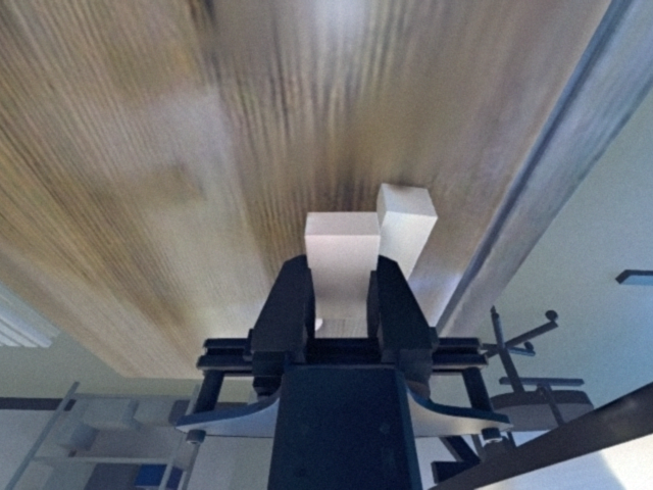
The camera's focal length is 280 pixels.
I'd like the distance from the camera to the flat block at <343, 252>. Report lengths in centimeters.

11.2 cm

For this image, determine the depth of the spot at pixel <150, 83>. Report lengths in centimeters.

14.3 cm

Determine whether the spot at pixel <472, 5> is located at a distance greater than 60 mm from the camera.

yes

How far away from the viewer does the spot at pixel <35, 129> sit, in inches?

6.4 in

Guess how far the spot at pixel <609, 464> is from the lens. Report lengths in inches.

5.0 in

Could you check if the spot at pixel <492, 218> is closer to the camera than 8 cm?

no

